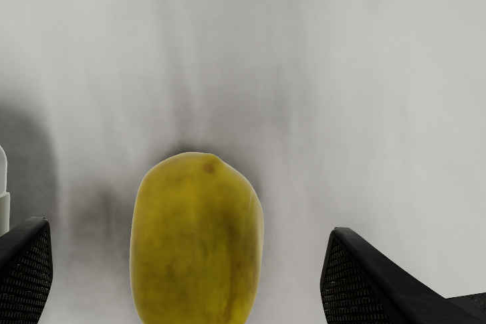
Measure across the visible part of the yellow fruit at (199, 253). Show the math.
Actual span ≈ 4.4 cm
Edges: (130, 247), (261, 259)
Span in the image = sqrt((261 - 130)^2 + (259 - 247)^2) = 132 px
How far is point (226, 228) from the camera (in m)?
0.130
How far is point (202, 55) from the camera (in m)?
0.171
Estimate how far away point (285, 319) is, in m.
0.178
